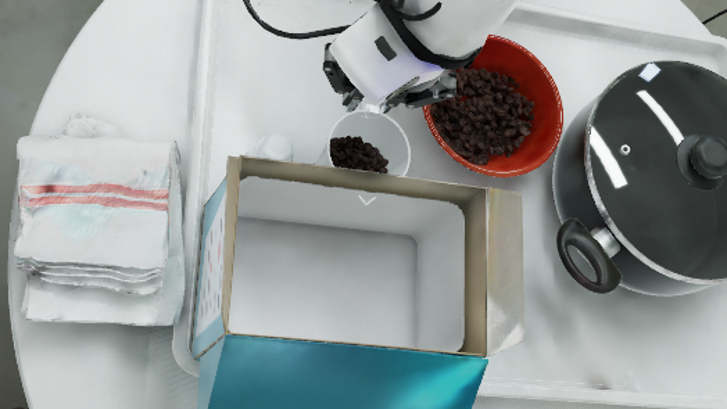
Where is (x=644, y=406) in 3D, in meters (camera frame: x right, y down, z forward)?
(0.302, 0.217, 1.194)

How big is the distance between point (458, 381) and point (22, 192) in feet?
1.426

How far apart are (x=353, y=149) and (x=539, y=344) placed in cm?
28.9

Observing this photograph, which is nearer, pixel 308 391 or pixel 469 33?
pixel 469 33

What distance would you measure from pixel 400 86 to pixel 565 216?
0.361 meters

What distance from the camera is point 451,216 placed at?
1.072 metres

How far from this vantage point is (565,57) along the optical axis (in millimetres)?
1284

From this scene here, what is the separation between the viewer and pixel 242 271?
1091mm

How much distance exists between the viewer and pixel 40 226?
1028 mm

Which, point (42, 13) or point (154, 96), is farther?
point (42, 13)

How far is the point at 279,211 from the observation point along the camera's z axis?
3.568 feet

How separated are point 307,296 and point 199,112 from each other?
0.688ft

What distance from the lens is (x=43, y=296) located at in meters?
1.010

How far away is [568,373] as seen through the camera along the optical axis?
1174 mm

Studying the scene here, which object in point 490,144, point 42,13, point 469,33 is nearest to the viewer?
point 469,33

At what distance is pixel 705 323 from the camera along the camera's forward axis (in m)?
1.240

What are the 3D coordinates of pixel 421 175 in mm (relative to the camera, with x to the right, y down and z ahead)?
(62, -31, 1187)

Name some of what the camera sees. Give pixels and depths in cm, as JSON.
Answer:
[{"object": "white towel", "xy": [82, 196], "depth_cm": 104.2}, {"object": "clear jug", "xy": [380, 129], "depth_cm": 109.2}, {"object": "black pot", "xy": [608, 257], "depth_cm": 110.4}, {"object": "glass pot lid", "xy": [704, 178], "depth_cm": 112.7}, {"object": "toy cookware box", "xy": [382, 290], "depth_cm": 112.8}]
